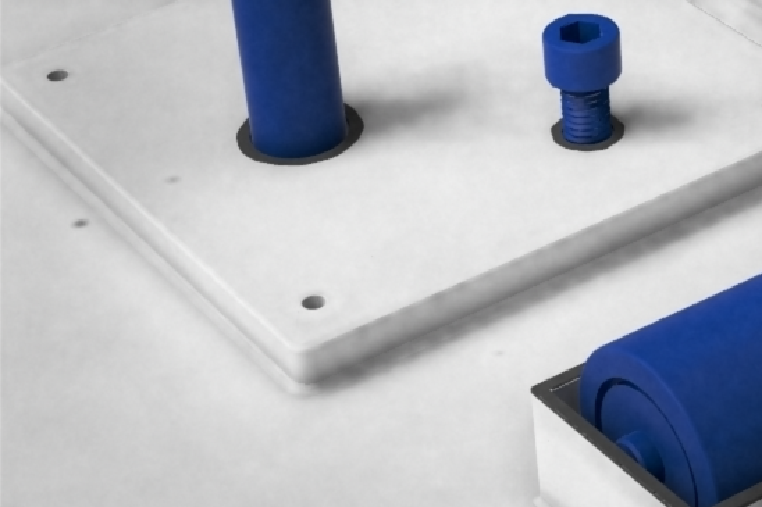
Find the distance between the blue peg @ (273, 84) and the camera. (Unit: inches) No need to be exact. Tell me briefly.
It's about 18 inches away.

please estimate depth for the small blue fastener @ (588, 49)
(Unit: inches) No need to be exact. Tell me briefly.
Around 18 inches.

